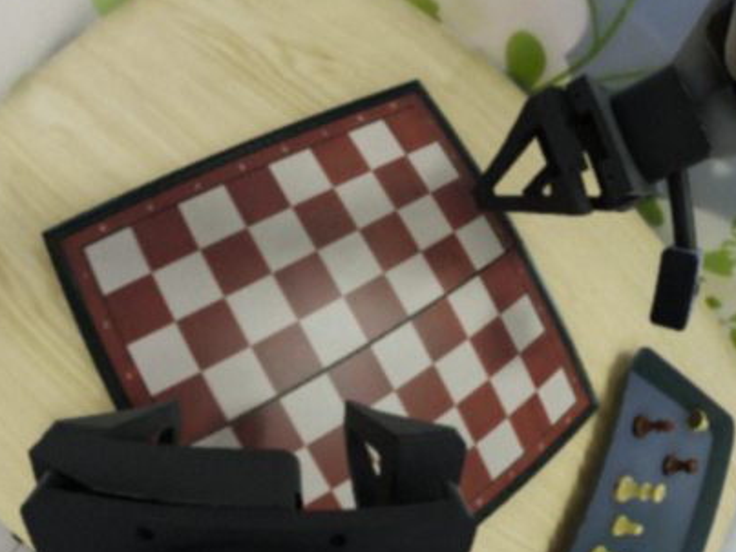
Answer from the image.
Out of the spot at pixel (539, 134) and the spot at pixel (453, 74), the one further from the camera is the spot at pixel (453, 74).
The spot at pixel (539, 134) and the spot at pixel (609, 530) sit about 15.7in from each other.
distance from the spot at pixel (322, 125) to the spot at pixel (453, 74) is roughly 7.1in
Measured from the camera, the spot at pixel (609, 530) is 14.8in away.
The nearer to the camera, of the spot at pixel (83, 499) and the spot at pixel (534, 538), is the spot at pixel (83, 499).
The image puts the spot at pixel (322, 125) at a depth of 12.9in.
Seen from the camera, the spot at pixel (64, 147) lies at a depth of 10.9in.
